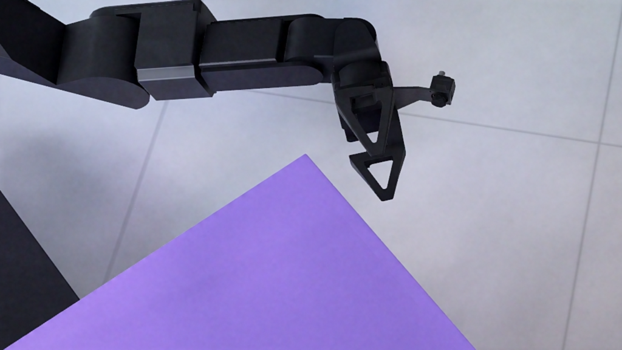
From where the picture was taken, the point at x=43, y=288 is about 2.56 meters away.
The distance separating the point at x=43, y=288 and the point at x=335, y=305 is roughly 1.04 meters.
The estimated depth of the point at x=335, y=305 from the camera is 1.63 meters.
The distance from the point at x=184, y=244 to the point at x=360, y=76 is 0.32 meters.
